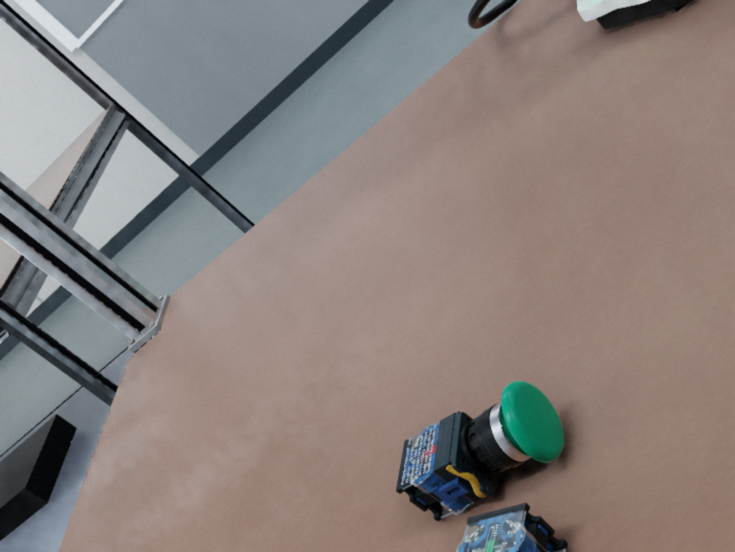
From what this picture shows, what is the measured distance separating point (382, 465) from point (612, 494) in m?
0.17

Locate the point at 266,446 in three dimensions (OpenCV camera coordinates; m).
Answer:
(-0.071, 0.119, 0.671)

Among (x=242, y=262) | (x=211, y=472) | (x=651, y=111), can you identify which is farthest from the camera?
(x=242, y=262)

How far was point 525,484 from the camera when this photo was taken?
17.73 inches

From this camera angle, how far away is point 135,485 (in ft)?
2.62

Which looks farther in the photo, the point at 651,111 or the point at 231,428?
the point at 231,428

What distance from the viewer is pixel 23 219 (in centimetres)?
98.6

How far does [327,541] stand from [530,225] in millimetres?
231

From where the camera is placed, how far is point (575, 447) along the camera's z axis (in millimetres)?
443

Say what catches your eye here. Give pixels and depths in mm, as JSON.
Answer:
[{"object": "green push button", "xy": [507, 431], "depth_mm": 438}]

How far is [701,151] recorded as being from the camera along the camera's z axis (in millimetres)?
526

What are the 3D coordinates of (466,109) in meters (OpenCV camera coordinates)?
(0.085, -0.142, 0.820)

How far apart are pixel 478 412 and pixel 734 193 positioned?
0.17 m

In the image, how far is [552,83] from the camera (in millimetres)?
727

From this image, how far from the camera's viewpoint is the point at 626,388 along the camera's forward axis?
0.44 metres

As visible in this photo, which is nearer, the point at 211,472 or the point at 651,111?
the point at 651,111

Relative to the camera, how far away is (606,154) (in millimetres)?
599

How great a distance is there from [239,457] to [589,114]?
343 millimetres
